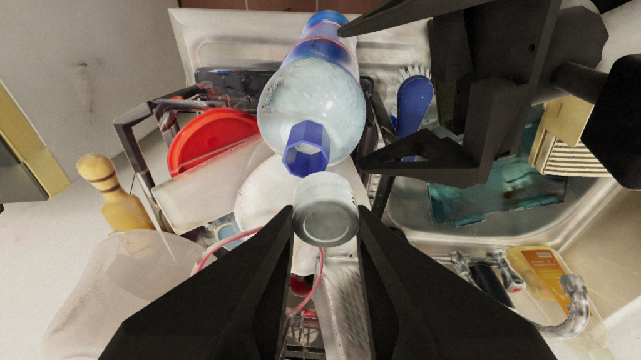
<question>Range to the wooden rolling pin near column 117, row 212 in millimeters? Reply in plain English.</question>
<answer>The scene depth at the wooden rolling pin near column 117, row 212 is 297 mm.</answer>
<question>nearer the camera? point column 277, row 44 or the chrome tap fixture near column 517, row 283
Reply in plain English.</question>
<answer>Comparing point column 277, row 44 with the chrome tap fixture near column 517, row 283, the nearer to the camera is point column 277, row 44.</answer>
<question>How far off is point column 322, row 41 from the chrome tap fixture near column 517, row 283 in millimeters? Reply in plain English.</question>
<answer>The vector from the chrome tap fixture near column 517, row 283 to point column 322, row 41 has a length of 621 mm.</answer>
<question>Estimate how far from the lens point column 462, row 178 is. In millimeters, please. Reply in plain English.</question>
<answer>In this image, the depth of point column 462, row 178 is roughly 177 mm.</answer>
